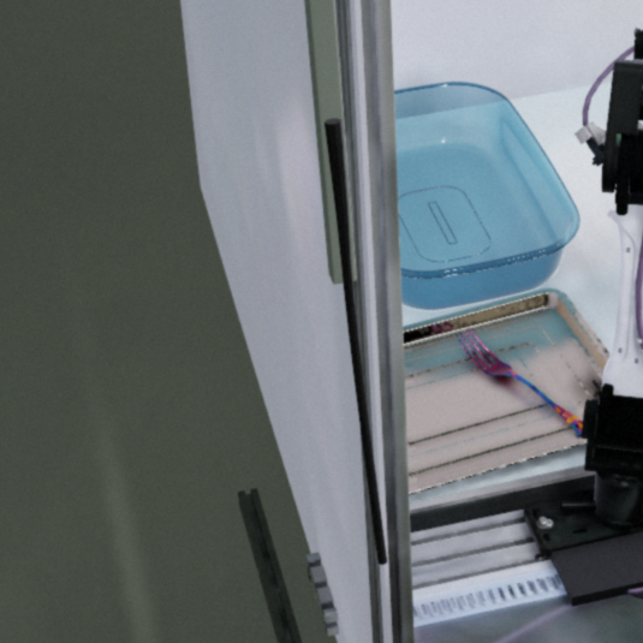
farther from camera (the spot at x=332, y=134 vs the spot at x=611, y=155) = The spot at x=611, y=155
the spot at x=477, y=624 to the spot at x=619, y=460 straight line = 22 centimeters
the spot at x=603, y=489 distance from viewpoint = 191 centimeters
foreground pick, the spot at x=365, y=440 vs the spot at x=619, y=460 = The spot at x=365, y=440
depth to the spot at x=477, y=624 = 187 centimeters
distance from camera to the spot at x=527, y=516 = 196 centimeters
